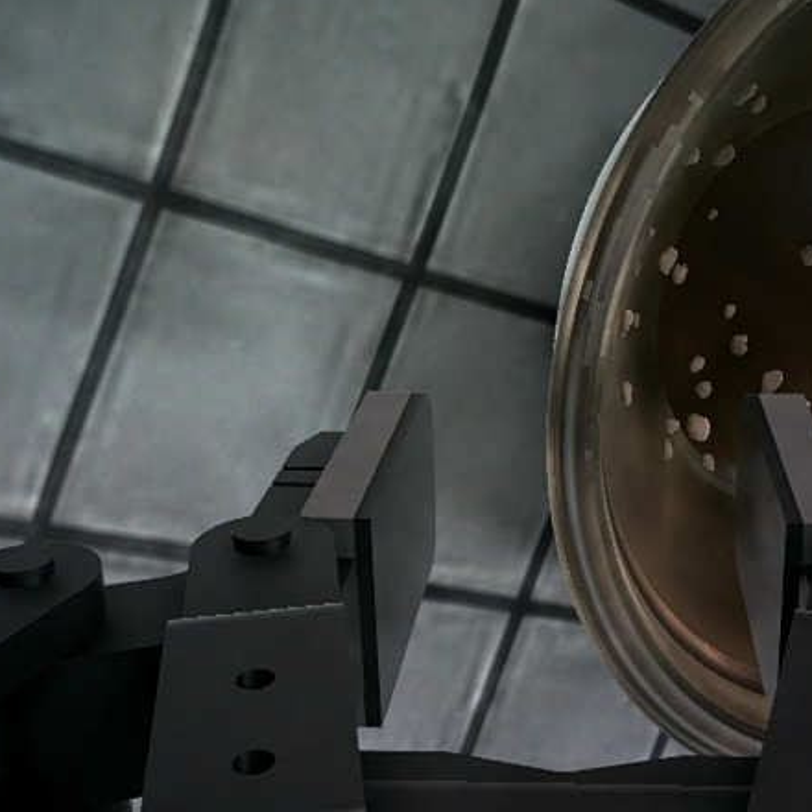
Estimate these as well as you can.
> Lateral shift needed to align the end effector with the spot at (377, 85) (inches)? Round it. Count right as positive.
-1
> Operator check: the spot at (96, 242) left or right of TCP?
left
> Advance the TCP 0.8 inches along its approach direction: would it remain short of the spot at (419, 336)? Reply YES or NO.
YES
> Exercise: find the lateral displacement from the fingertips to the spot at (419, 336). (Unit: inches) Round it. Count right as positive.
-1
